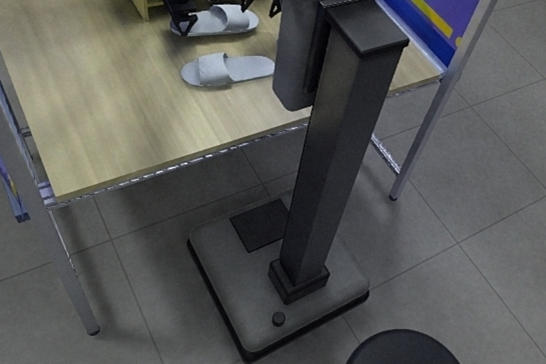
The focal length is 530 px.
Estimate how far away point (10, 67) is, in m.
1.31
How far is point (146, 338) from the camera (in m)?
1.70
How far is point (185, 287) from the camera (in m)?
1.83
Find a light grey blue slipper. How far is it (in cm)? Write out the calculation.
Pixel: (213, 19)
Opposite edges: (221, 5), (223, 33)
Size in the image = sqrt((223 - 221)**2 + (33 - 5)**2) = 28 px
True size ~ 8.2 cm
Distance = focal length * true size / size in the image = 530 * 8.2 / 28 = 155.2 cm
